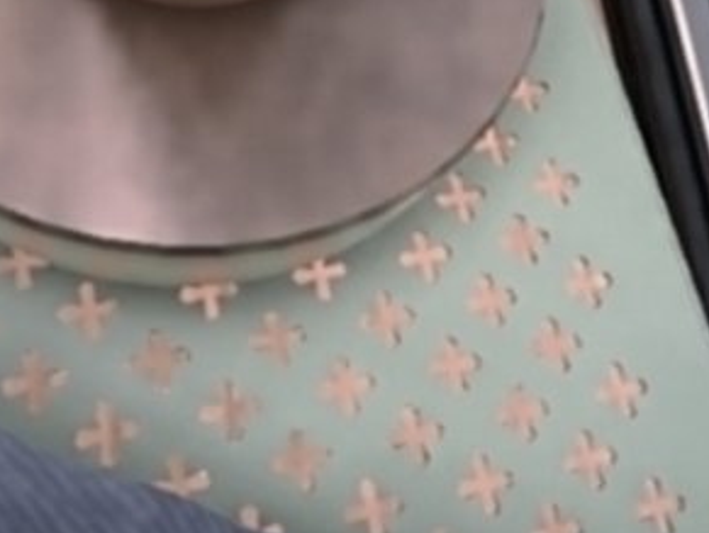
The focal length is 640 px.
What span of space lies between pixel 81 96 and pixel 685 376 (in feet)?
0.305

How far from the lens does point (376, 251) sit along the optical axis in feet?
0.310

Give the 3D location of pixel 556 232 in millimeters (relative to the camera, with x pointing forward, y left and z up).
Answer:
(104, -29, 5)

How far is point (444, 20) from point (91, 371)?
0.064 meters

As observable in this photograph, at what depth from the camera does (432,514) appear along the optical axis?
8.8 cm

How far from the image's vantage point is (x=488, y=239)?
0.329ft

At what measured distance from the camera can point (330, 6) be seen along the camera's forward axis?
8.0cm

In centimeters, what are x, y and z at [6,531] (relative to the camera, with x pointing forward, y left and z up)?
(3.6, 2.1, -1.6)

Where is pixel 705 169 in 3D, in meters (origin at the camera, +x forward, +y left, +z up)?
(0.290, -0.139, 0.041)

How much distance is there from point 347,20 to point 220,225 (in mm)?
31

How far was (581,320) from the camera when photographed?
102 millimetres

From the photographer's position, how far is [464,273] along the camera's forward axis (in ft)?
0.320

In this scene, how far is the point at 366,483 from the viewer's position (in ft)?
0.780

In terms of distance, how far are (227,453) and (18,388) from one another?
0.534ft

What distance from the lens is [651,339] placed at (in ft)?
0.342

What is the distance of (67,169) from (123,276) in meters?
0.017

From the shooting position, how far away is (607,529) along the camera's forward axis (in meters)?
0.095

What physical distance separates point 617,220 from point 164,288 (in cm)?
7.0
